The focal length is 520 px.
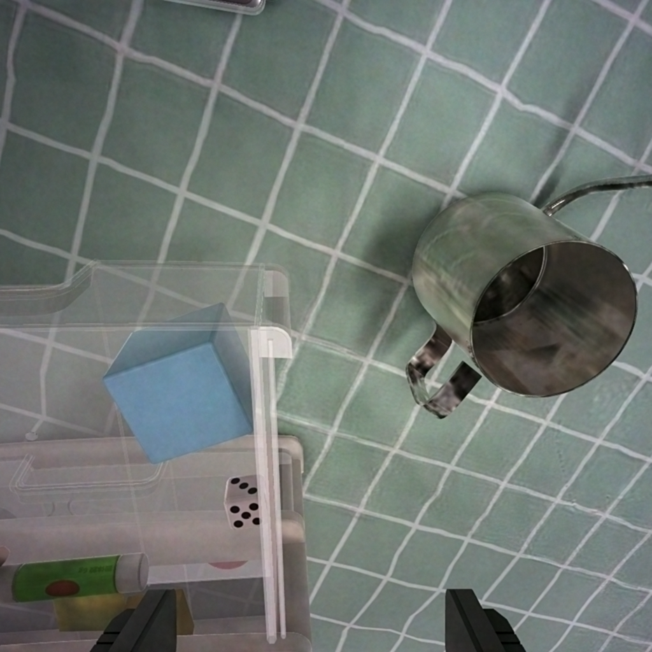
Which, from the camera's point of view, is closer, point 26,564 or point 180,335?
point 180,335

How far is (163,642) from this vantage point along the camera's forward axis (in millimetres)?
138

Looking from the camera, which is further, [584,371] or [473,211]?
[473,211]

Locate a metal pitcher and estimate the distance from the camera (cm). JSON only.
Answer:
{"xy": [523, 323], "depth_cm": 26.3}

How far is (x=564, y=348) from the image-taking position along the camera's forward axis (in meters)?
0.228

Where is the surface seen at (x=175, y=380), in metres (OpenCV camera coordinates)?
(-0.046, 0.016, 0.159)

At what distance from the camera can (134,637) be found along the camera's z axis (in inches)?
4.88

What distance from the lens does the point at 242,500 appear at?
7.99 inches

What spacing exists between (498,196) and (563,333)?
2.70 inches

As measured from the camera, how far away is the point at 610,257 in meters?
0.193

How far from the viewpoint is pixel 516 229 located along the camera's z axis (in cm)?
19.8

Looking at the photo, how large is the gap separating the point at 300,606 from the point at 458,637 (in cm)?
9.4

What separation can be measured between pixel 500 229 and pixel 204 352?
4.83 inches

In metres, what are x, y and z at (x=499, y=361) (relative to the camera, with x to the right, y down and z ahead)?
(0.078, 0.016, 0.236)

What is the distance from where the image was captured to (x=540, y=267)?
267 millimetres

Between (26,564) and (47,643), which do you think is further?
(26,564)

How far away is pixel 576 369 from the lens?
8.38 inches
